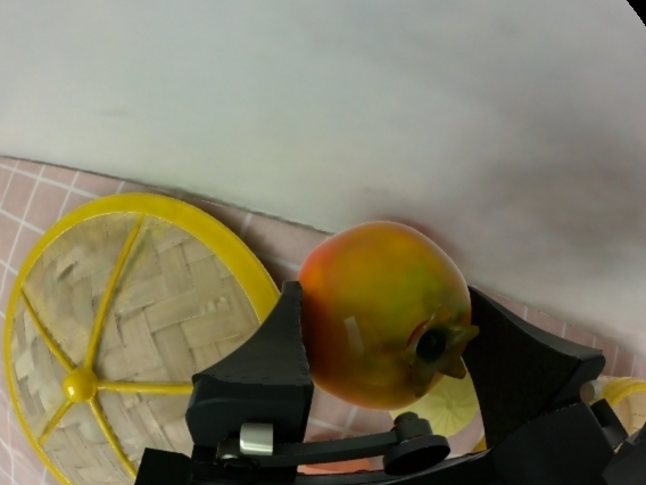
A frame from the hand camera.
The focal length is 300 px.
Depth difference? the spot at (460, 417) vs. the glossy round fruit @ (415, 320). In meters, please. Roughly is fine. Number only. 0.03
Please tell me the depth of the spot at (24, 270) as seen from the camera. In meters, please. Roughly is fine. Number only. 0.13
What's the as-the-crow-flies distance from the spot at (221, 297) to the glossy round fruit @ (415, 320) in meters? Roughly is fine. Number only. 0.09
What's the 3D distance the spot at (121, 76) to the spot at (444, 259) in meters? Roughly is fine. Number only. 0.12
Estimate depth: the spot at (180, 436). In meters, please. Roughly is fine. Number only. 0.11
How far away does the spot at (496, 434) sit from the point where this was shot in meters? Roughly is fine. Number only. 0.08
How much distance separates the camera from the spot at (121, 76) in meters? Roughly is fine. Number only. 0.07
